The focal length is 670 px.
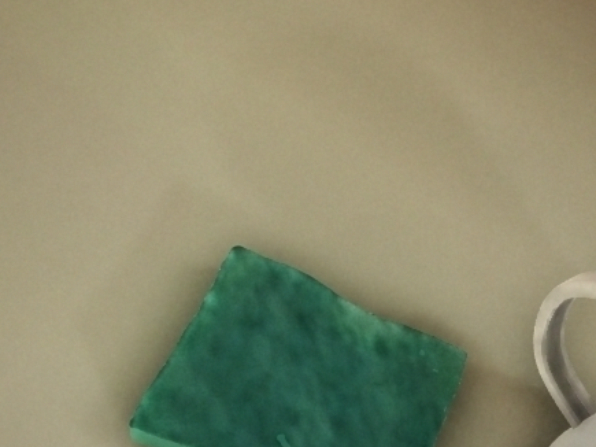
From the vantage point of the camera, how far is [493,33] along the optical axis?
0.30 m

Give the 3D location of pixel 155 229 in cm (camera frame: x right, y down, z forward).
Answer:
(-4.6, 0.2, 22.3)

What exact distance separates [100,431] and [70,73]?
0.13m

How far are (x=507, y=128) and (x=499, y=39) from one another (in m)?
0.05

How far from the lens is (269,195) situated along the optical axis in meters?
0.24

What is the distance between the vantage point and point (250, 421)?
17.6 centimetres

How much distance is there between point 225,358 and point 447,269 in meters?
0.09

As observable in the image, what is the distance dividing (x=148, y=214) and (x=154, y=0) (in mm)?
100

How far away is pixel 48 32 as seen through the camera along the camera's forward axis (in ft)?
0.84

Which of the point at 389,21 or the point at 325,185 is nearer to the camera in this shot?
the point at 325,185

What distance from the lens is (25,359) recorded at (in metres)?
0.20

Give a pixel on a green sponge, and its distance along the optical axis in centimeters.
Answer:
(263, 335), 18.9 centimeters

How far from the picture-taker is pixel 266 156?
0.805ft

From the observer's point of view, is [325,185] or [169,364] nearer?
[169,364]

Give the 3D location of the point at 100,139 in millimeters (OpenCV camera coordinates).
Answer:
(-68, -29, 237)

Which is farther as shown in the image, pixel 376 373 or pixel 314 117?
pixel 314 117

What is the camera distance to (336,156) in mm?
251

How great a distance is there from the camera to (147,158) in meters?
0.24
